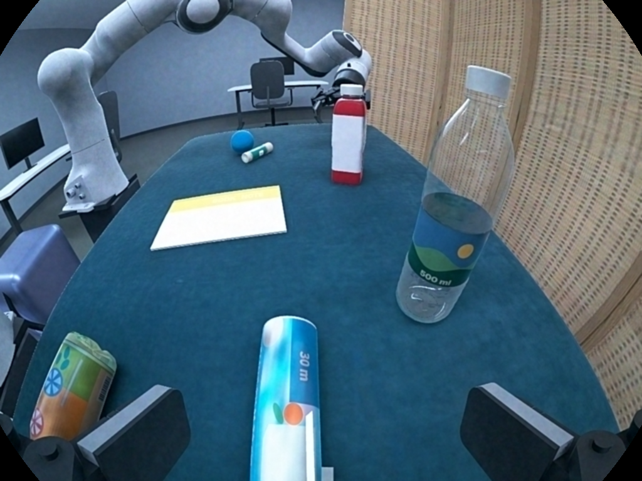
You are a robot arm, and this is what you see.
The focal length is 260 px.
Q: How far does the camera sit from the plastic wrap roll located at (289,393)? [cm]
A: The camera is 14.7cm from the plastic wrap roll located at (289,393).
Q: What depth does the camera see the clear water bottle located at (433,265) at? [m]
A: The camera is 0.192m from the clear water bottle located at (433,265).
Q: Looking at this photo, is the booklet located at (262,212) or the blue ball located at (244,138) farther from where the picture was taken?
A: The blue ball is further.
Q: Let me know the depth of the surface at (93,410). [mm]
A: 119mm, roughly.
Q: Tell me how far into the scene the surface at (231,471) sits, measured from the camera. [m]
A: Approximately 0.128m.
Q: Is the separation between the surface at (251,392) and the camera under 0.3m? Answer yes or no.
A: Yes
